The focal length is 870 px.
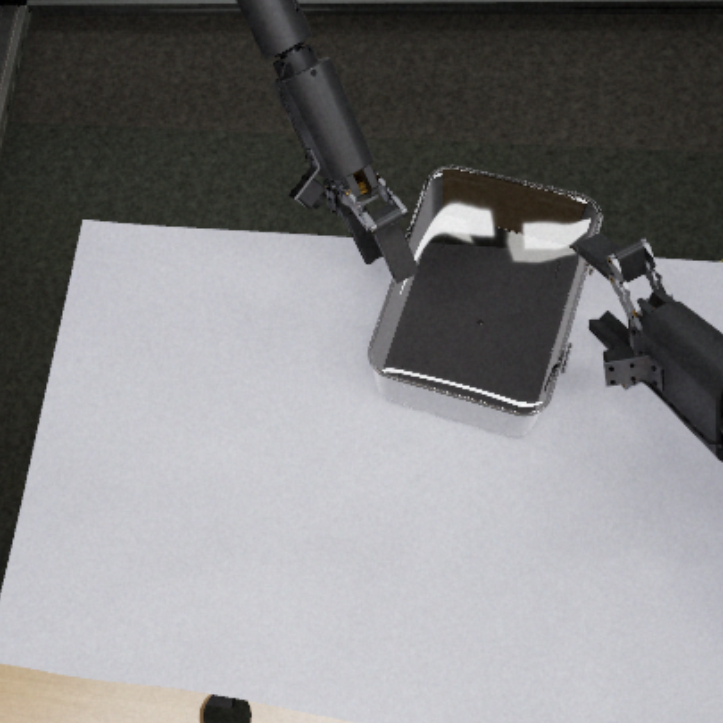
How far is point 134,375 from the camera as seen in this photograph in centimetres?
93.5

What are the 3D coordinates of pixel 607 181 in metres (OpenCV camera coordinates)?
(0.480, -0.353, 1.735)

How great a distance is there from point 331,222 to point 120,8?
72.9 centimetres

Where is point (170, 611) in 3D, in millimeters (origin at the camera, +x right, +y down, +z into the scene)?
(-191, 249, 850)

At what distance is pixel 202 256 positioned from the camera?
977 mm

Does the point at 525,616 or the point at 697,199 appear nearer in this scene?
the point at 525,616

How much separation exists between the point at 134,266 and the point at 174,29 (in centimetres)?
116.8

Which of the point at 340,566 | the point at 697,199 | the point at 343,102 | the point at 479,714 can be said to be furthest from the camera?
the point at 697,199

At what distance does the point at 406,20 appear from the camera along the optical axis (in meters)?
1.899

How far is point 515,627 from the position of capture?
2.709 feet

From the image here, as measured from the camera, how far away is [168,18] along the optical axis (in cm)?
195.1

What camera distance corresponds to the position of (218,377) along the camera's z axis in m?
0.928

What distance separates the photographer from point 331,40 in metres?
1.898

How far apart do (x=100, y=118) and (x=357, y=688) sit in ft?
4.827

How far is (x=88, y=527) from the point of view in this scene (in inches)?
34.75

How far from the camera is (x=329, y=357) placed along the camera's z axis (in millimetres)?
927

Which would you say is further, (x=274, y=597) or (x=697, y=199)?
(x=697, y=199)

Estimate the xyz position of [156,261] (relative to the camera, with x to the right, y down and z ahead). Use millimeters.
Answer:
(-236, -114, 979)

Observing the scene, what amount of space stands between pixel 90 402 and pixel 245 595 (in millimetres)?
272

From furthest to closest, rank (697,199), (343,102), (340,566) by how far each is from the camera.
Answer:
(697,199)
(340,566)
(343,102)

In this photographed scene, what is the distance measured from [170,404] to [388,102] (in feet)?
3.671

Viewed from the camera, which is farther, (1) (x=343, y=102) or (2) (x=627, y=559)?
(2) (x=627, y=559)

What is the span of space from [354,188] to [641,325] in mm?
266
